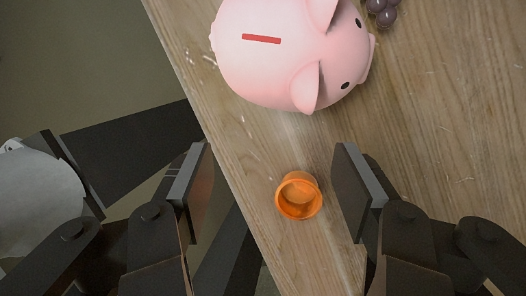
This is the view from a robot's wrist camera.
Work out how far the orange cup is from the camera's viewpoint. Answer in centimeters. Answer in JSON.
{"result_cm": 34.6}
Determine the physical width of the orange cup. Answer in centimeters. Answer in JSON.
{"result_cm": 5.8}
